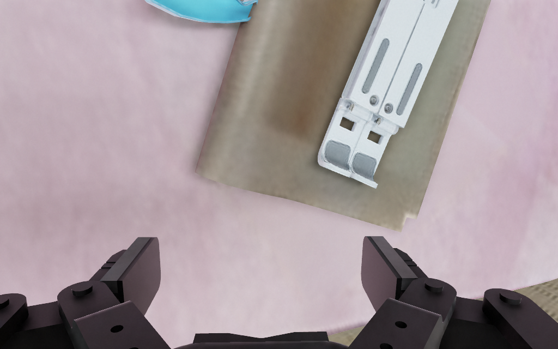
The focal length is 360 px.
### How far left or right should I steer the arm to line up with the white folded laptop stand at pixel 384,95?
A: right by 10.1 centimeters
B: left by 10.1 centimeters
A

### I'd like to know the vertical offset, gripper frame, from my fingers' line to the white folded laptop stand.
A: down by 6.4 centimeters
B: up by 6.4 centimeters
B

### Is the spot at pixel 551,138 positioned to the left or right of the gripper in this frame?
A: right
B: left
A

### tool tip to the spot at pixel 417,89, in tool frame
A: right by 13.1 centimeters, then down by 6.8 centimeters, then forward by 16.9 centimeters
B: left by 13.1 centimeters, then up by 6.8 centimeters, then forward by 16.9 centimeters
C: right by 13.1 centimeters, then up by 6.8 centimeters, then forward by 16.9 centimeters
D: left by 13.1 centimeters, then down by 6.8 centimeters, then forward by 16.9 centimeters
C

### In the gripper's frame, what is the left/right and up/down move toward the spot at pixel 189,331?
A: right by 6.3 centimeters, then down by 13.1 centimeters
B: right by 6.3 centimeters, then up by 13.1 centimeters
C: left by 6.3 centimeters, then up by 13.1 centimeters
D: left by 6.3 centimeters, then down by 13.1 centimeters
D

### What is the vertical displacement of the spot at pixel 551,138 from the gripper axis in the end effector's frame?
up by 1.6 centimeters

